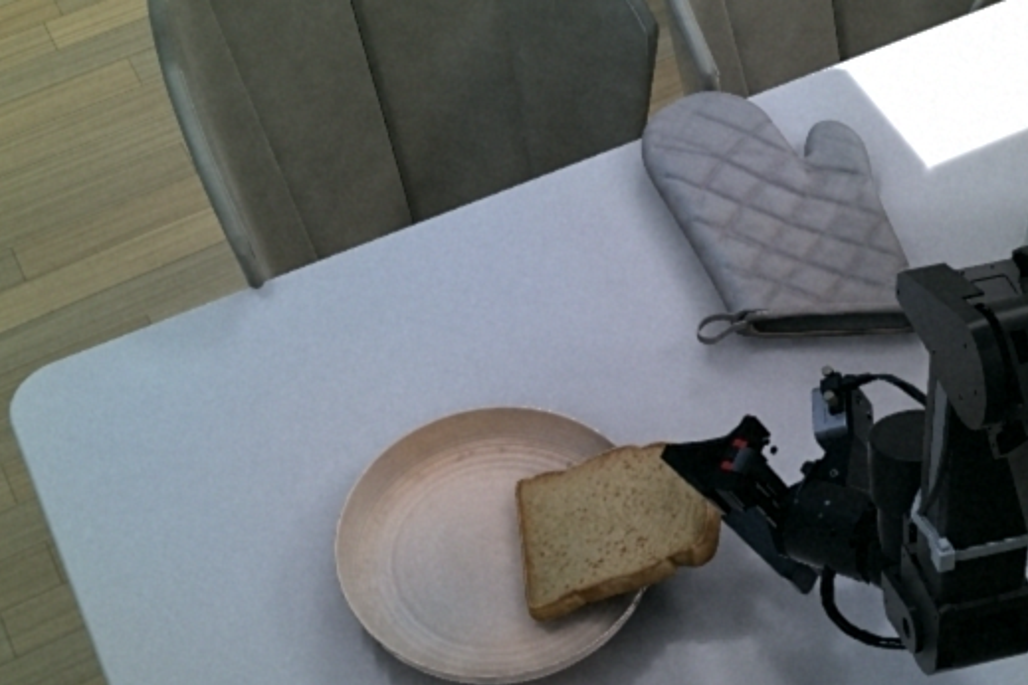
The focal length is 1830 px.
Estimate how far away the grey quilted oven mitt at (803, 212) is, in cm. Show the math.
Real span ≈ 15.7 cm
Edges: (691, 247), (877, 190)
Span in the image = sqrt((877 - 691)^2 + (247 - 190)^2) = 195 px
Depth = focal length * real span / span in the image = 1830 * 15.7 / 195 = 147.3 cm
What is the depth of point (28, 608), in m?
2.182
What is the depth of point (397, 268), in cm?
148.6
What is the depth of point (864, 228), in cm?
144.5
